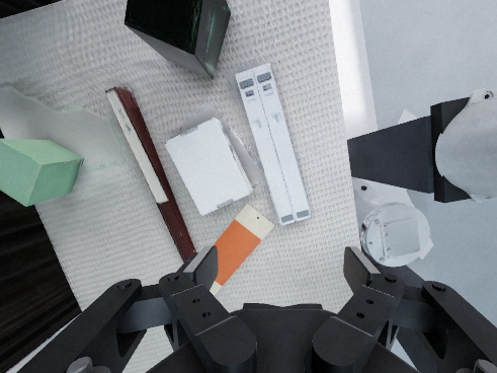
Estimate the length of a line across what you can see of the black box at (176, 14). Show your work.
Actual size ≈ 13.9 cm
Edge pixels: (126, 8), (228, 22)
Size in pixels = √((228 - 126)² + (22 - 8)²) = 103 px
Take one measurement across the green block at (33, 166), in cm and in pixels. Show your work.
Actual size ≈ 11.4 cm
Edge pixels: (19, 202), (44, 139)
Size in pixels = √((44 - 19)² + (202 - 139)²) = 68 px
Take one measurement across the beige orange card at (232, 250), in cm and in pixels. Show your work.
Actual size ≈ 6.7 cm
Edge pixels: (218, 238), (244, 260)
Size in pixels = √((244 - 218)² + (260 - 238)²) = 34 px
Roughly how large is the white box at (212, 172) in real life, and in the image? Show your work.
Actual size ≈ 13.3 cm
Edge pixels: (190, 128), (228, 203)
Size in pixels = √((228 - 190)² + (203 - 128)²) = 84 px
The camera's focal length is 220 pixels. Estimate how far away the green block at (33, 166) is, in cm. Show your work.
Distance = focal length × actual size / size in pixels = 220 × 11.4 / 68 = 36.9 cm
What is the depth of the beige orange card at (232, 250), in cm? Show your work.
Distance = focal length × actual size / size in pixels = 220 × 6.7 / 34 = 43.4 cm
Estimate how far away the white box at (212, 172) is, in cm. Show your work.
Distance = focal length × actual size / size in pixels = 220 × 13.3 / 84 = 34.8 cm
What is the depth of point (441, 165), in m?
0.369
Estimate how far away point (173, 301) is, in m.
0.077
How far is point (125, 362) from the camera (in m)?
0.083
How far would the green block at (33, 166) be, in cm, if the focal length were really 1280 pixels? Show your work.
Distance = focal length × actual size / size in pixels = 1280 × 11.4 / 68 = 214.6 cm
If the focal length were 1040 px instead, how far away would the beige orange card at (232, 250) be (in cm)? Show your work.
Distance = focal length × actual size / size in pixels = 1040 × 6.7 / 34 = 204.9 cm
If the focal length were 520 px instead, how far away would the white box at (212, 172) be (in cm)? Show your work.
Distance = focal length × actual size / size in pixels = 520 × 13.3 / 84 = 82.3 cm
